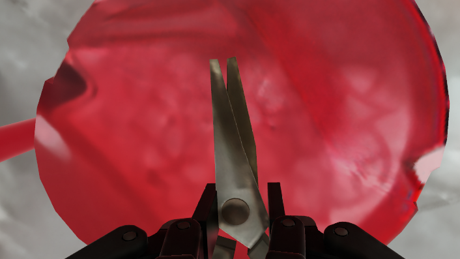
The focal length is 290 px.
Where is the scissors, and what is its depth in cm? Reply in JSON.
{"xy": [240, 166], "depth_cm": 14.1}
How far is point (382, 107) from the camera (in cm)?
24.3
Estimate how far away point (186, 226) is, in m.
0.106
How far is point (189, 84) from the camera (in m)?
0.249
